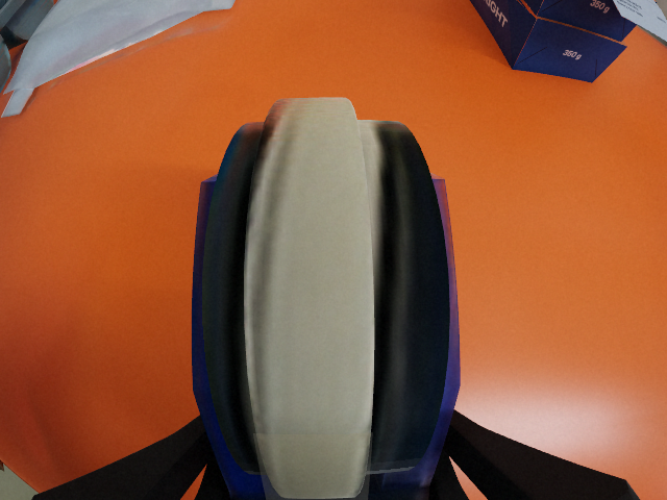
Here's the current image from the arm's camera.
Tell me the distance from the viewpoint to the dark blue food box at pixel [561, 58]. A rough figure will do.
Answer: About 8in.
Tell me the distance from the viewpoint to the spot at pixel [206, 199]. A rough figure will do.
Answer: About 3in.
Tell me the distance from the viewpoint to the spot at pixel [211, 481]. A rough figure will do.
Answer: About 3in.
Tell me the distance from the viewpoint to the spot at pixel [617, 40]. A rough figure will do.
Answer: About 6in.
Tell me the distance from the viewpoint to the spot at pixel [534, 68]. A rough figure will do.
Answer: About 8in.
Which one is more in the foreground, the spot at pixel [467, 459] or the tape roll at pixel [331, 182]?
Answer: That would be the tape roll at pixel [331, 182].
